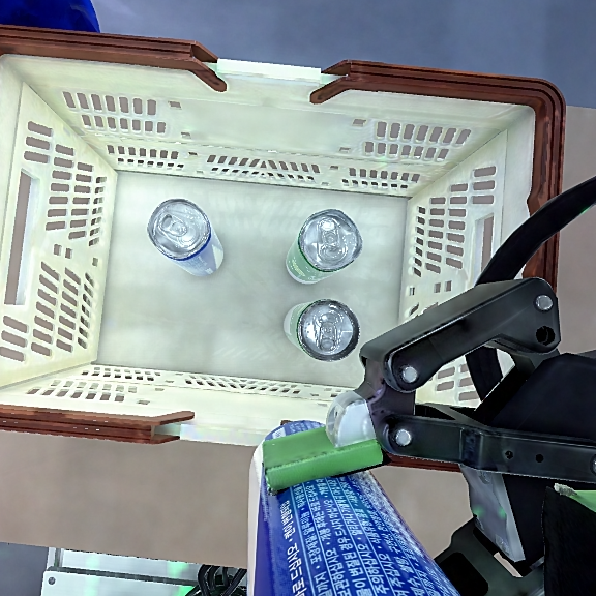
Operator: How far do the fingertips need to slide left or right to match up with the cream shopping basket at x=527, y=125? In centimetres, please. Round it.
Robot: Right by 18 centimetres
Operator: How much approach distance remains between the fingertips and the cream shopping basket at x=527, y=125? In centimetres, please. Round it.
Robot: 17 centimetres
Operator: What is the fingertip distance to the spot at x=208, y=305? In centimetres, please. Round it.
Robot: 36 centimetres
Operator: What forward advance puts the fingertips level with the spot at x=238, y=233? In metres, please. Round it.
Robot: 0.35 metres
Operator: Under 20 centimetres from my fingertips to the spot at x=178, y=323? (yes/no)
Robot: No
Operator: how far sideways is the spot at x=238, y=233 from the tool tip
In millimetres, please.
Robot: Left by 24 millimetres
